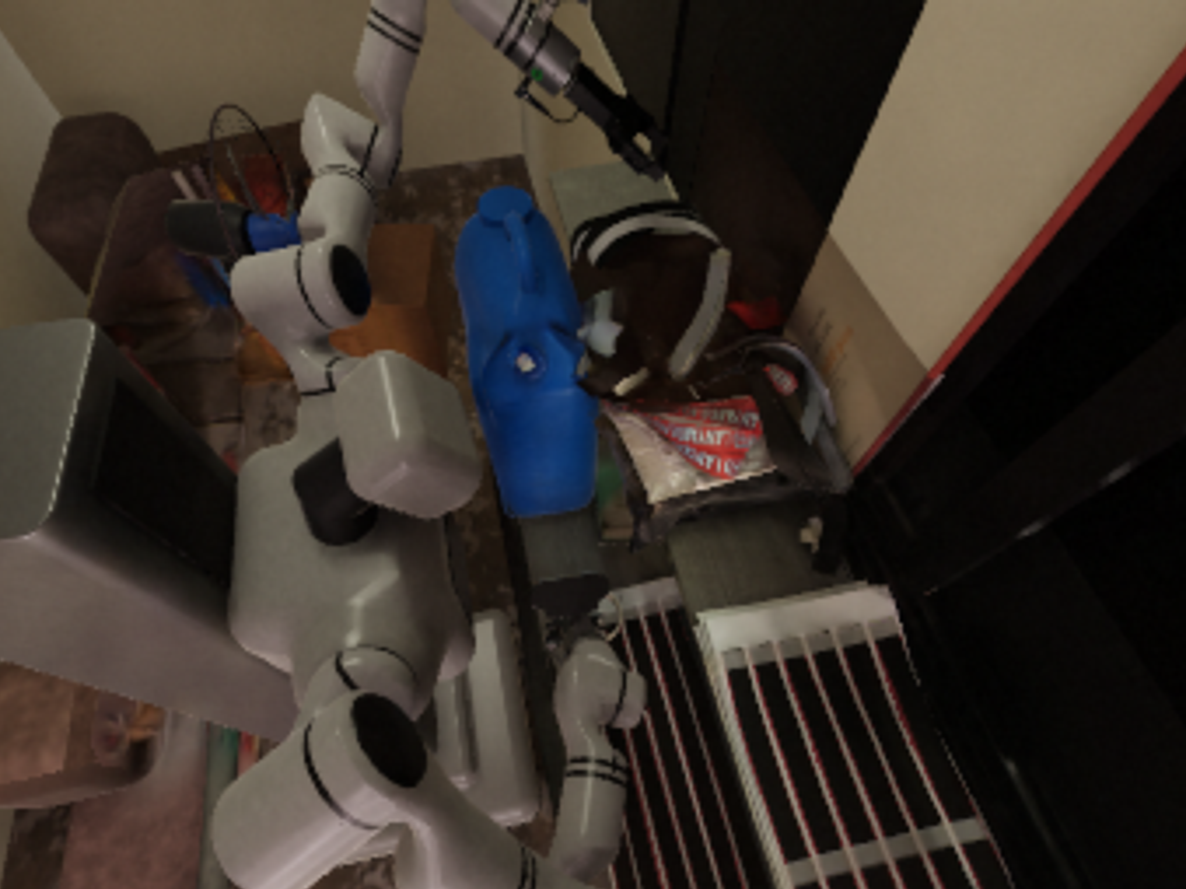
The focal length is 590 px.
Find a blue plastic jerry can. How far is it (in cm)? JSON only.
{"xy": [523, 302], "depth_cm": 70.8}
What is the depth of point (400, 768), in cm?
35.0
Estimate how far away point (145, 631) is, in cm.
45.3
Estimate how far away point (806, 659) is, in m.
0.649
